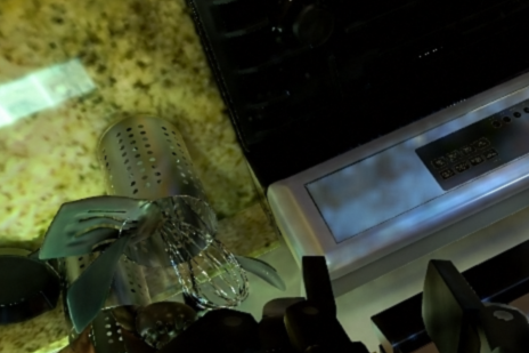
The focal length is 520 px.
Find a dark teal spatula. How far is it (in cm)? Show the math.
Position in the image: (88, 285)
Opposite edges: (70, 319), (128, 232)
Size in pixels = √((128 - 70)² + (319 - 232)²) = 105 px
True size ≈ 12.2 cm
Distance = focal length × true size / size in pixels = 520 × 12.2 / 105 = 60.4 cm
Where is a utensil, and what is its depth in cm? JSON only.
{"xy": [60, 230], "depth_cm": 52.5}
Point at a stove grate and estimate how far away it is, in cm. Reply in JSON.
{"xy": [225, 55], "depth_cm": 69.4}
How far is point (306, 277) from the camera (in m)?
0.149
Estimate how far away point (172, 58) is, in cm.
68.4
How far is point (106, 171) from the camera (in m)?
0.680
